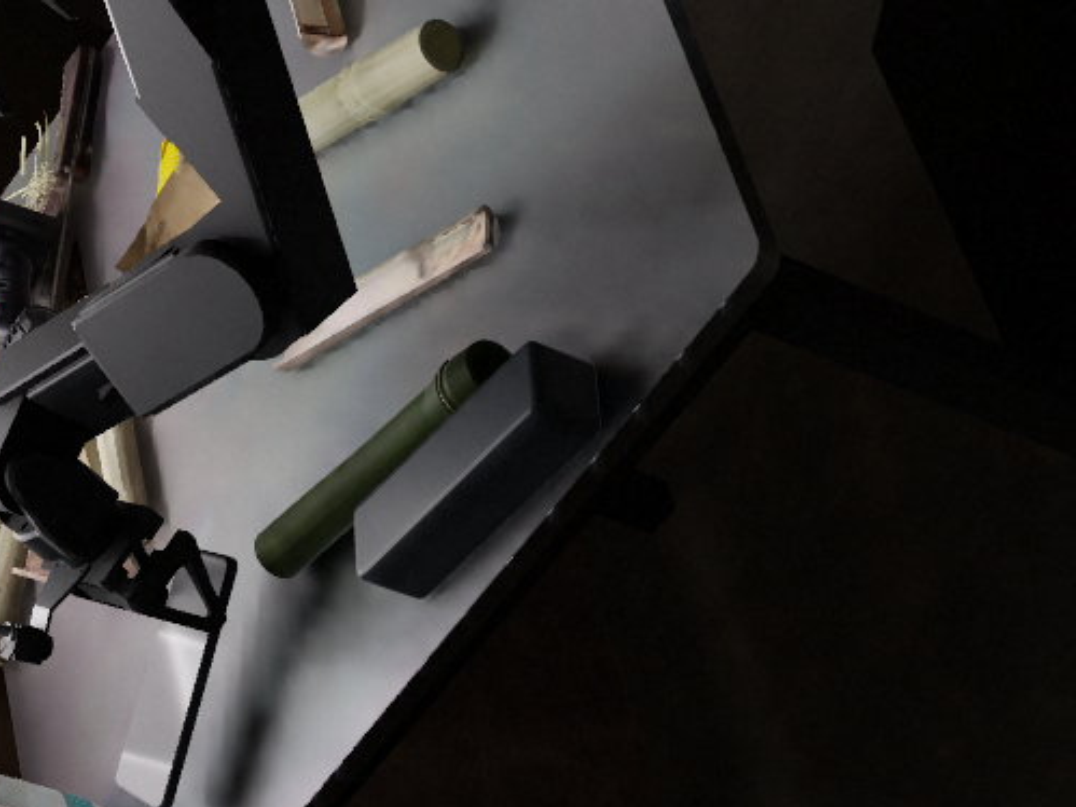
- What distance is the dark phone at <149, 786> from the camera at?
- 9.3 feet.
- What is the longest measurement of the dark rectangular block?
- 0.7 feet.
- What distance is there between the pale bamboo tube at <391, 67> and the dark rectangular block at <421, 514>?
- 1.3 feet.
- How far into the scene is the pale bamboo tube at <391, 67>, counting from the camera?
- 9.5 feet.
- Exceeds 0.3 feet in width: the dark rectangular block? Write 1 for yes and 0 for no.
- 0
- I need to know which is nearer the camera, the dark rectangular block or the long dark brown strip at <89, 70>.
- The dark rectangular block.
